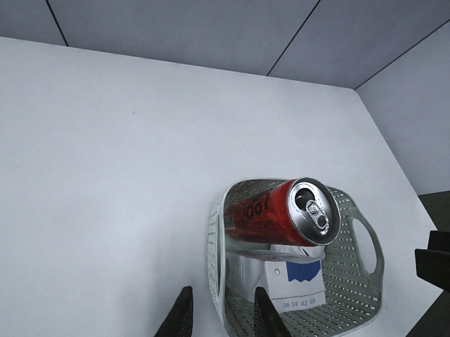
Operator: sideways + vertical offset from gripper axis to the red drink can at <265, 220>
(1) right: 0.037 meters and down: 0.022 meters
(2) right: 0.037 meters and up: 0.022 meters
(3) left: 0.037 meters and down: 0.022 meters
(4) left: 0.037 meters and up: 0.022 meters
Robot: 2
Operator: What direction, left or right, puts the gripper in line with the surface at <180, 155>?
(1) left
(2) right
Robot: 1
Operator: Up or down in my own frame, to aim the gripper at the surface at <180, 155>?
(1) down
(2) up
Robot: 2
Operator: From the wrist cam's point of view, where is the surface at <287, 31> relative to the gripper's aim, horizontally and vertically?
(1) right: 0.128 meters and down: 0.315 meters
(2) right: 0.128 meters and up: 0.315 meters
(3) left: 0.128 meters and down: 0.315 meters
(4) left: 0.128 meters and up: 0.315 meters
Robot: 2
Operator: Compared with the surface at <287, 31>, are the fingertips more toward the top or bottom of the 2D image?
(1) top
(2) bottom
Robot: 2
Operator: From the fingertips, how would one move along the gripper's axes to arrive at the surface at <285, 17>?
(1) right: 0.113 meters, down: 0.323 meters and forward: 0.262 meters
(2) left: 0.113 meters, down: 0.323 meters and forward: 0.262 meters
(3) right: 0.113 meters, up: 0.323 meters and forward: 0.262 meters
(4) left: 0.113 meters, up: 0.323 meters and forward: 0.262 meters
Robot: 3
